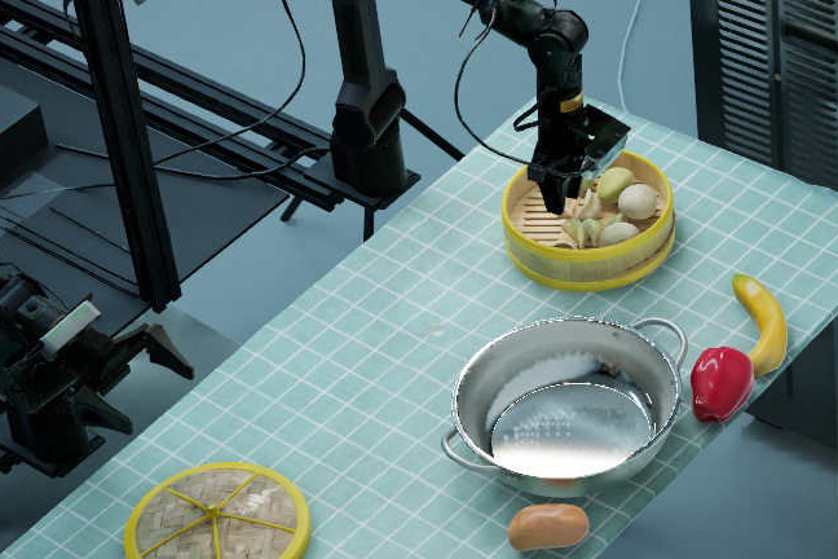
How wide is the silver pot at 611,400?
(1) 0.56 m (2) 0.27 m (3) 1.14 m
2
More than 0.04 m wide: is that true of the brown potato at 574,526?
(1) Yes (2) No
1
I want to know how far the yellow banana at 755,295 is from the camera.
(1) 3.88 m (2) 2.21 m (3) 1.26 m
1
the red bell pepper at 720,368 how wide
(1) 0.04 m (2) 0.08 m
2
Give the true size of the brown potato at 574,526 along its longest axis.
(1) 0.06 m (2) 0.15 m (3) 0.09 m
3
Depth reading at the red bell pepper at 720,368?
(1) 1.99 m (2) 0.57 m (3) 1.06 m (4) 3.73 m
4
